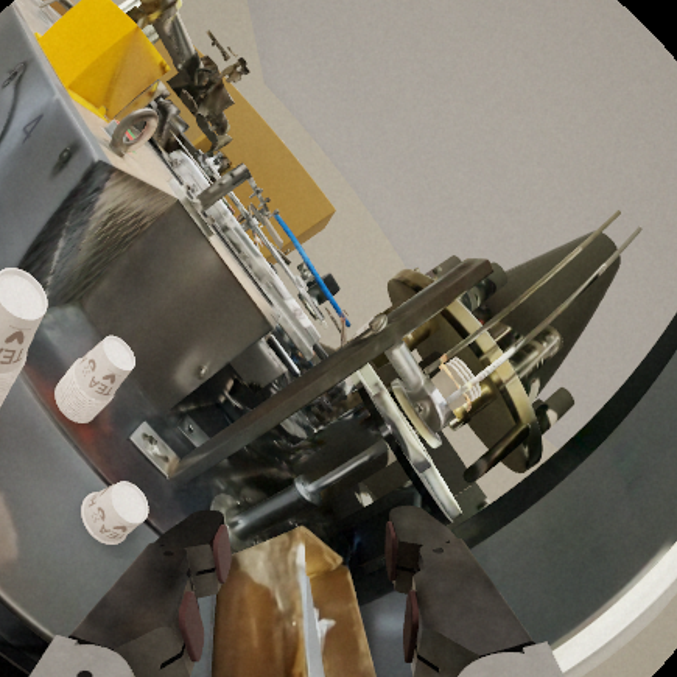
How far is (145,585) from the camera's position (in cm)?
7.9

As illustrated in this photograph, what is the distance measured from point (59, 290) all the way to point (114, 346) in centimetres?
11.5

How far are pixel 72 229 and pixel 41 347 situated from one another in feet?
0.400

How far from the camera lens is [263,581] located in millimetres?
222

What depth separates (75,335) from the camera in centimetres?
26.6

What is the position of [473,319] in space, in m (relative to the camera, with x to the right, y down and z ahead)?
(0.185, -0.027, 0.413)

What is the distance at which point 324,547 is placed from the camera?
0.938ft

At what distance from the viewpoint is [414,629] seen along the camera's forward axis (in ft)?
0.243

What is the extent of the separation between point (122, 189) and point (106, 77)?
0.128m

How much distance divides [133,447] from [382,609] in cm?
32.6

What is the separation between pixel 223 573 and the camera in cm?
12.9

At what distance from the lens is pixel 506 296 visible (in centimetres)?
52.5

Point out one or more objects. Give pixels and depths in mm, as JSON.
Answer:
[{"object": "white cup", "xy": [114, 512], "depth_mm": 163}, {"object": "yellow guard box", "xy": [126, 59], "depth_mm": 164}]

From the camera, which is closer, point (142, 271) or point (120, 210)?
point (120, 210)

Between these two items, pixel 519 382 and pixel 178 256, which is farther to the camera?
pixel 519 382

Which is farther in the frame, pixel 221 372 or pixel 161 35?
pixel 221 372

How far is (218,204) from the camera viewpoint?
411 mm

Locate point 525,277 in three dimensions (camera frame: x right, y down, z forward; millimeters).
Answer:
(362, -120, 543)
